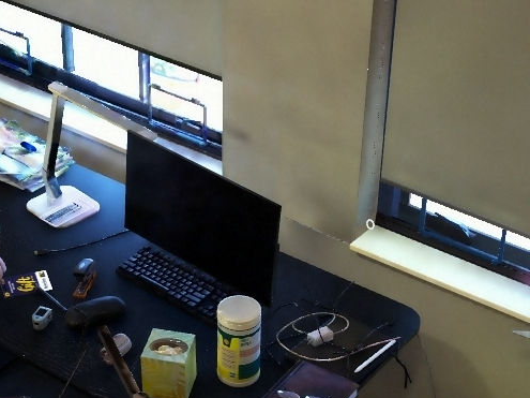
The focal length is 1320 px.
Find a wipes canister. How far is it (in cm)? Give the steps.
Pixel: (243, 367)
Edges: (217, 353), (259, 353)
Size in pixels = 259 − 217 = 42 px
Physical size ≈ 10.6 cm
Depth = focal length × physical size / size in pixels = 1320 × 10.6 / 42 = 333.1 cm
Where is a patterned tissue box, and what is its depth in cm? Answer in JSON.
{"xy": [173, 358], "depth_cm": 319.7}
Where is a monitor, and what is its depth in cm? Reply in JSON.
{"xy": [214, 209], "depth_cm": 342.5}
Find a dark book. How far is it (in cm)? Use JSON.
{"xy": [304, 381], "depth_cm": 324.3}
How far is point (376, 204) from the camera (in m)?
3.755
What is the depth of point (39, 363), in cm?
338.9
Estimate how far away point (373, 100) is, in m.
3.504
